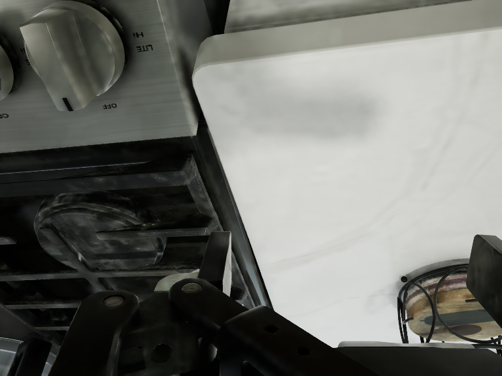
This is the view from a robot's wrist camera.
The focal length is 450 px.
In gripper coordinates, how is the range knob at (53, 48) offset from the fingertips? left: 13.1 cm, up: 7.1 cm and forward: 6.7 cm
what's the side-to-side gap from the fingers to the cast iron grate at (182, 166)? left: 8.1 cm
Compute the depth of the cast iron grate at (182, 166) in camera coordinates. 28.7 cm
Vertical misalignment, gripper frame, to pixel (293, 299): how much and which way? down: 18.9 cm
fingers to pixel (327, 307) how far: 33.7 cm
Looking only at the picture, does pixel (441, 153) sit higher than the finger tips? yes
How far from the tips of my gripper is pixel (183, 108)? 14.4 cm
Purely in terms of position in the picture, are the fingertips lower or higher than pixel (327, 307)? higher
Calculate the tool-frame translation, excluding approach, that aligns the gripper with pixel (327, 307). right: 4.7 cm and down: 20.1 cm
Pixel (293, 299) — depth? 48.0 cm
